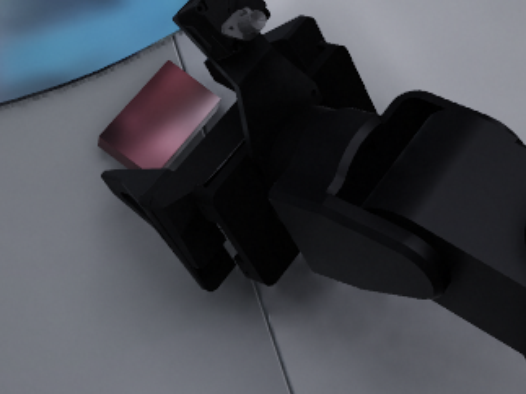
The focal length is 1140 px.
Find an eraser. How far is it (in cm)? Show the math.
Pixel: (189, 103)
Edge pixels: (121, 164), (196, 81)
Size in the image = √((196 - 121)² + (164 - 81)²) = 112 px
Real size ≈ 5.9 cm
Depth = focal length · real size / size in the image = 1140 · 5.9 / 112 = 60.1 cm
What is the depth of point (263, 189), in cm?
50.8
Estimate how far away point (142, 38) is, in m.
0.613
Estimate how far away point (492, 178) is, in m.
0.456
